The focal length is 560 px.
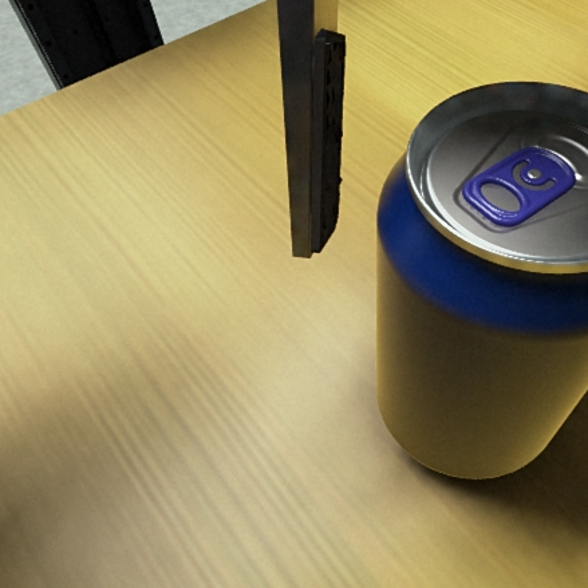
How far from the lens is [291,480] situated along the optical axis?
19.6cm

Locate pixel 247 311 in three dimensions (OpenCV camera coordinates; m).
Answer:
(-0.019, 0.008, 0.241)

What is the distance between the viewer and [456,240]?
0.103 m

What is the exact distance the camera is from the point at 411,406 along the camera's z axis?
15.5cm

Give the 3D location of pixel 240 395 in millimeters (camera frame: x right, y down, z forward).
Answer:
(-20, 40, 218)

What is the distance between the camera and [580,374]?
0.120 metres

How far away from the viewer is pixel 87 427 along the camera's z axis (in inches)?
8.61

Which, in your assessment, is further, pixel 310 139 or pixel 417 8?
pixel 417 8

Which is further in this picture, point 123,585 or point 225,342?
point 225,342

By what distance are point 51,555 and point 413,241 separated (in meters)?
0.163

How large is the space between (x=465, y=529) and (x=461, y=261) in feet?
0.376

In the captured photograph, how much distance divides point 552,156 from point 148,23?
2.345 feet

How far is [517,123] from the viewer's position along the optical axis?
0.124 metres

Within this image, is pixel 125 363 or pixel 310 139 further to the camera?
pixel 125 363

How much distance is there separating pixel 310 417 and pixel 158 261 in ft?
0.343

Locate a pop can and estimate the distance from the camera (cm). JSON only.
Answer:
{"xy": [583, 201], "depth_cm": 10.9}

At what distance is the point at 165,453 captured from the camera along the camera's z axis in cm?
20.8

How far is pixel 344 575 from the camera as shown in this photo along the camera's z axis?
0.575 ft
